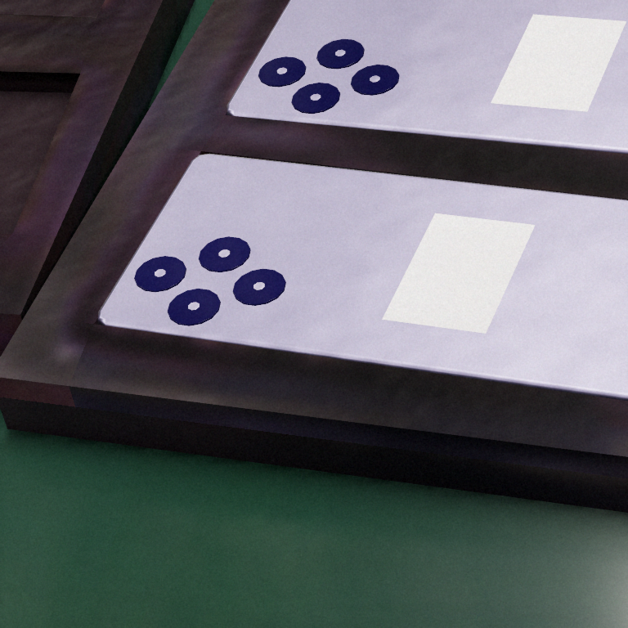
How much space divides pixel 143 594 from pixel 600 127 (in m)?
0.191

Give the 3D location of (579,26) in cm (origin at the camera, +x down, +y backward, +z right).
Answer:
(-8.6, -72.2, 7.9)

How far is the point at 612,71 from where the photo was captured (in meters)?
0.703

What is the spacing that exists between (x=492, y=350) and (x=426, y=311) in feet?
0.081

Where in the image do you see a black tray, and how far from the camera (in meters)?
[571, 451], 0.594 meters

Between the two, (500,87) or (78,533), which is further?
(500,87)

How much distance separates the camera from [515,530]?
60.6 centimetres

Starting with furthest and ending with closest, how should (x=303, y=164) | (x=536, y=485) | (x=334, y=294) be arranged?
(x=303, y=164)
(x=334, y=294)
(x=536, y=485)

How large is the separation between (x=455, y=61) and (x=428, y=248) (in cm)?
8.5

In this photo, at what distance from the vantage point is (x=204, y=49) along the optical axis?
747 mm

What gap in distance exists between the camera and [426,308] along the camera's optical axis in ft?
2.099

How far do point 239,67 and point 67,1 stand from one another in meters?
0.084

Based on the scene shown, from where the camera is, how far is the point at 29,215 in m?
0.699

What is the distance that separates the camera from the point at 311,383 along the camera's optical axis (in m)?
0.627

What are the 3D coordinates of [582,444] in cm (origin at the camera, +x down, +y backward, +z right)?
(3.2, -59.5, 6.6)

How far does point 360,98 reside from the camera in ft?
2.341

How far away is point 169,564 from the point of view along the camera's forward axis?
0.617 metres

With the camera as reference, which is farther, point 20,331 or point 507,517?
point 20,331
